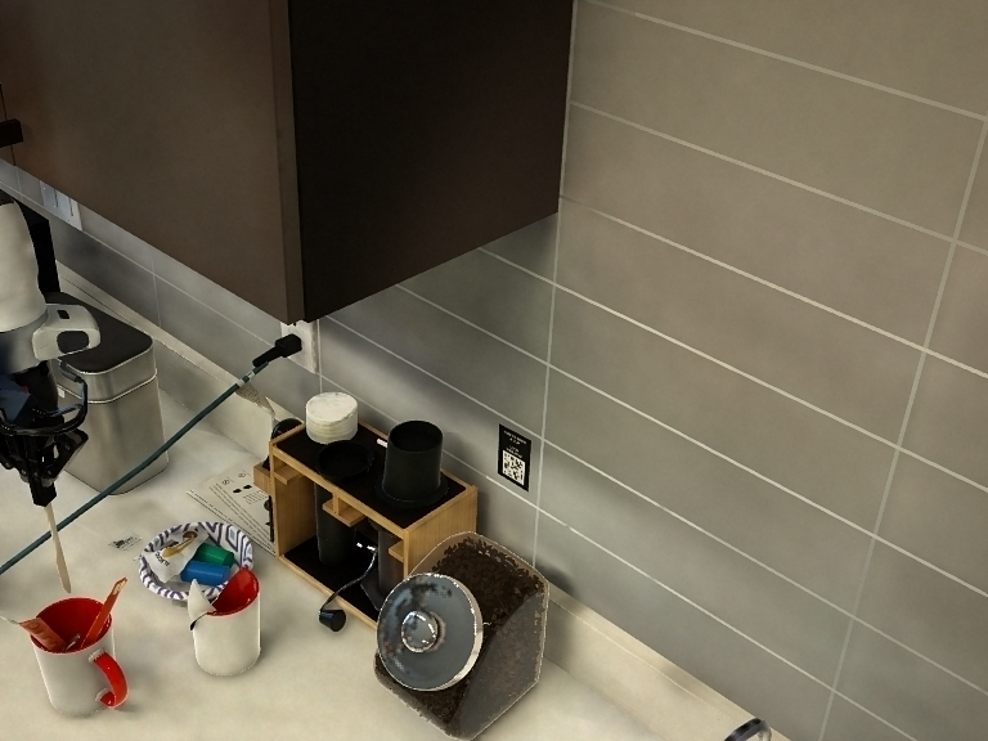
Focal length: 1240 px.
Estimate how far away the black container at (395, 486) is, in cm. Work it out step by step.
Physical span: about 11.0 cm
Edges: (411, 420), (411, 510)
Span in pixels = 510 - 420 = 90 px
Distance = focal length * physical span / span in pixels = 1240 * 11.0 / 90 = 151.6 cm
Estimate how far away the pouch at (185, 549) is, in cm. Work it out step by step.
Physical span: about 8.5 cm
Edges: (150, 568), (207, 538)
Span in pixels = sqrt((207 - 150)^2 + (568 - 538)^2) = 64 px
Distance = focal length * physical span / span in pixels = 1240 * 8.5 / 64 = 164.7 cm
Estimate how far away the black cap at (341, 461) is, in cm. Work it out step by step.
Physical span: about 7.3 cm
Edges: (313, 461), (372, 461)
Span in pixels = 372 - 313 = 59 px
Distance = focal length * physical span / span in pixels = 1240 * 7.3 / 59 = 153.4 cm
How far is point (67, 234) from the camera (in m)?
2.11
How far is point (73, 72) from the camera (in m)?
1.16
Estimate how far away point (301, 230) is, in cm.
102.4
